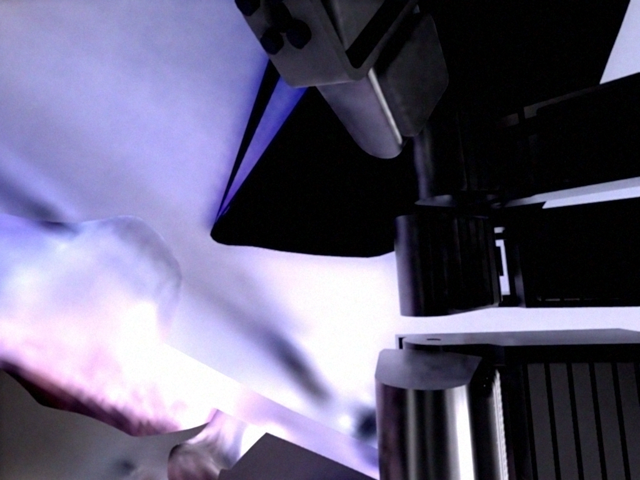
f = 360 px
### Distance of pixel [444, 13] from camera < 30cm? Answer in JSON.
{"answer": true}

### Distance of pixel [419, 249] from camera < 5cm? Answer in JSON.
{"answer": false}

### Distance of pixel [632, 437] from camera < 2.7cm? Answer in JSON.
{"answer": false}

